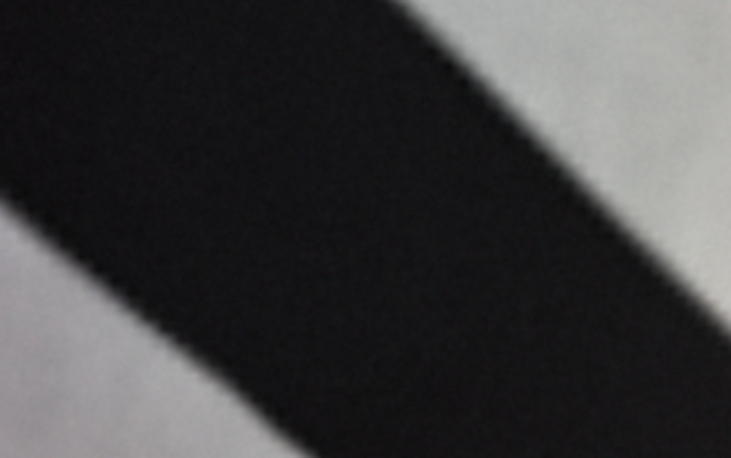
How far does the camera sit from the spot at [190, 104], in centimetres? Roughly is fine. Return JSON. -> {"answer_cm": 4}
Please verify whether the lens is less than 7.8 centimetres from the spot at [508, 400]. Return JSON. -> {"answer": true}
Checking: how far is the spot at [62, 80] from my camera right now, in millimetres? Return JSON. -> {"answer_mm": 39}
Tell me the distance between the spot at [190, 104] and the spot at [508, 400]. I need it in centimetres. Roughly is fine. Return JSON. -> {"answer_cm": 1}
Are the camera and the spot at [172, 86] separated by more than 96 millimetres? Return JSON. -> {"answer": false}
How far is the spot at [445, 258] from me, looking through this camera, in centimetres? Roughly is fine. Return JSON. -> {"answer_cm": 4}
